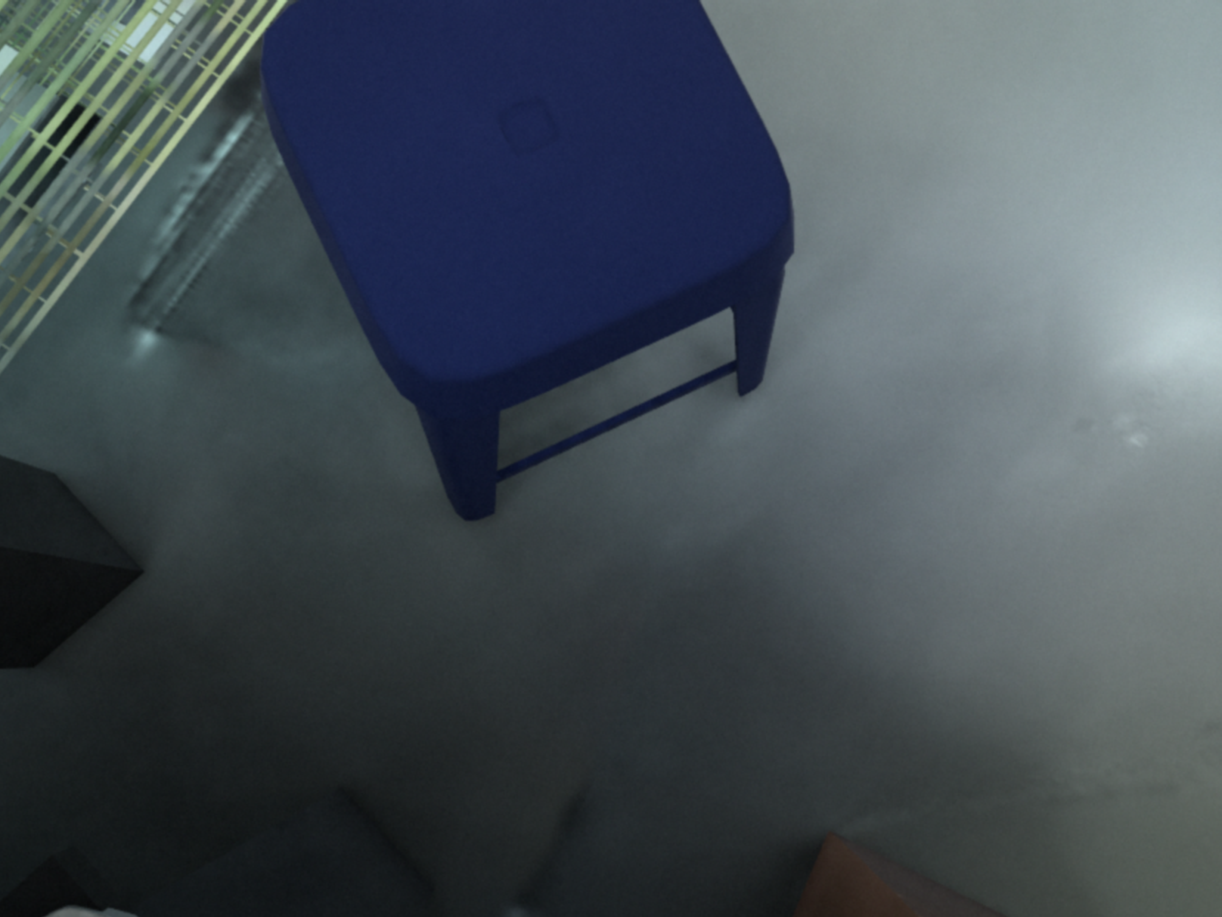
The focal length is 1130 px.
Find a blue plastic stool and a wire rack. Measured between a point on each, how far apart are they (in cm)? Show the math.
Blue plastic stool: pixel (549, 225), depth ~ 80.2 cm
Wire rack: pixel (30, 139), depth ~ 103.1 cm
Gap in the image plane ~ 51.7 cm
Depth gap = 103.1 - 80.2 = 22.9 cm
Total distance = sqrt(gap in the image plane**2 + depth gap**2) = sqrt(51.7**2 + 22.9**2) = 56.5 cm
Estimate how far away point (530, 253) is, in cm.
79.8
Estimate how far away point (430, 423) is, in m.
0.880
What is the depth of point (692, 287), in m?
0.808
